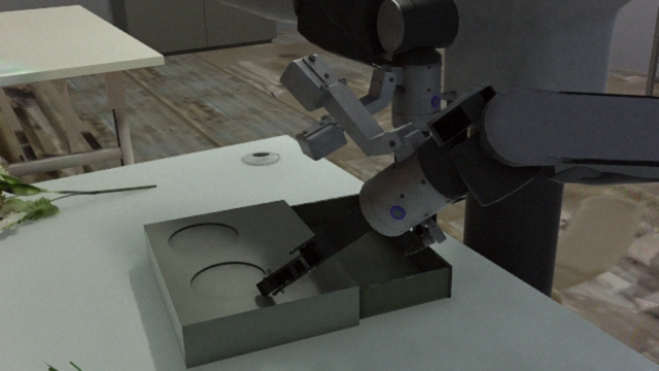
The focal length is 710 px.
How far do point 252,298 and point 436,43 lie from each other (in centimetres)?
34.4

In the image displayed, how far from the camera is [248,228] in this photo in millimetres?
850

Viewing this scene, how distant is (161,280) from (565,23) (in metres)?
0.533

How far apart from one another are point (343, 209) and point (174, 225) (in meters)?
0.228

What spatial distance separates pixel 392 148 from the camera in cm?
59.7

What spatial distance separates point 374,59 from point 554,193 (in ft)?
0.999

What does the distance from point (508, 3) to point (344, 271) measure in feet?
1.146

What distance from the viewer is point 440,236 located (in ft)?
2.035

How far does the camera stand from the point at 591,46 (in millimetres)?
830

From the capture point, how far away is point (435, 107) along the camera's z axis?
2.645ft

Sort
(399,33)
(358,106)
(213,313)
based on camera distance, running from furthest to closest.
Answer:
(399,33) → (213,313) → (358,106)

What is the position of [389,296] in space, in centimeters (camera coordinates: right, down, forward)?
(6.4, 11.7, 74.8)

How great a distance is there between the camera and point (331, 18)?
85.2cm

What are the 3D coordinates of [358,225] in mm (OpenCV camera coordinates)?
(26, 36, 637)

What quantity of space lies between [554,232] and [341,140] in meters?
0.360

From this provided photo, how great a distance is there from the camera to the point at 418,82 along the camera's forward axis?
790mm

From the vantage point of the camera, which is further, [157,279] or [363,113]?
[157,279]

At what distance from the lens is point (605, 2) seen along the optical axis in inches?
31.28

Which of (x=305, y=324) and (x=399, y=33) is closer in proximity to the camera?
(x=305, y=324)

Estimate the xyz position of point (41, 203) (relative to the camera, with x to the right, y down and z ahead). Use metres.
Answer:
(-0.406, 0.025, 1.001)

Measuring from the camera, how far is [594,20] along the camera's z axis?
0.816 meters

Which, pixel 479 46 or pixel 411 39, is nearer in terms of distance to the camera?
pixel 411 39

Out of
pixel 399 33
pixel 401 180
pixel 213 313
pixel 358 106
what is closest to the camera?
pixel 401 180
